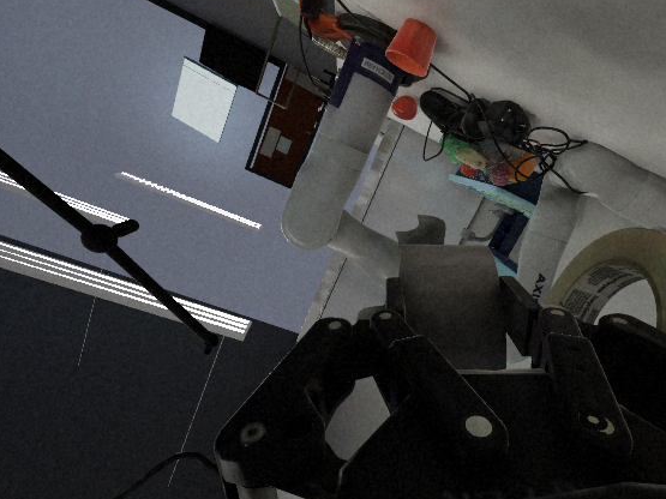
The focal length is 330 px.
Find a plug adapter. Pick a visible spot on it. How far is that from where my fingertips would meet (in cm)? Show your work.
Where the fingertips would meet: pixel (447, 292), depth ~ 17.0 cm
Plug adapter: pixel (517, 125), depth ~ 51.3 cm
Ahead = object depth - fingertip depth = 51.3 - 17.0 = 34.3 cm
Right of the fingertips ~ 18.0 cm
Down from the fingertips ~ -22.2 cm
Total distance = sqrt(ahead**2 + right**2 + down**2) = sqrt(34.3**2 + 18.0**2 + (-22.2)**2) = 44.6 cm
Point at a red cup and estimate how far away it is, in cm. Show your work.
Location: (406, 47)
Edge pixels: (402, 69), (425, 24)
Size in the image = sqrt((425 - 402)**2 + (69 - 24)**2) = 51 px
Actual size ~ 6.4 cm
Distance = focal length * actual size / size in the image = 330 * 6.4 / 51 = 41.4 cm
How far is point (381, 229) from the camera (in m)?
1.42
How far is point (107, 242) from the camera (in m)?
0.49
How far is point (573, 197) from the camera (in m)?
0.57
